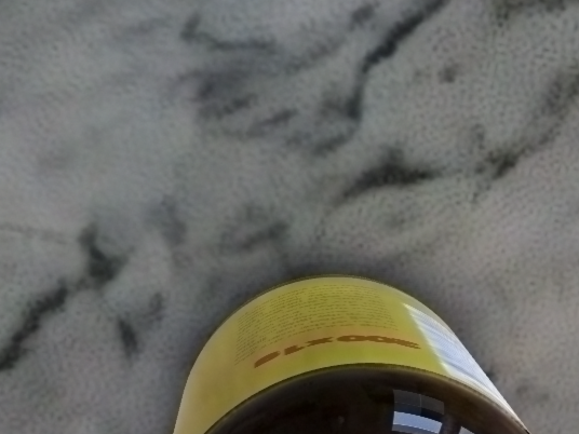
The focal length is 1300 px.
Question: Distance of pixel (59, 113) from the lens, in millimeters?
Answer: 344 mm

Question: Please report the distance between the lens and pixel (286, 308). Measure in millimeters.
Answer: 304 mm

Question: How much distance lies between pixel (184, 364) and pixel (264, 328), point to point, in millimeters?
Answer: 67 mm

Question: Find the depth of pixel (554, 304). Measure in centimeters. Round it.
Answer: 35 cm

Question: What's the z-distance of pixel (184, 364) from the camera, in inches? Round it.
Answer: 14 in

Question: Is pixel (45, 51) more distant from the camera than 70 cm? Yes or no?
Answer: no

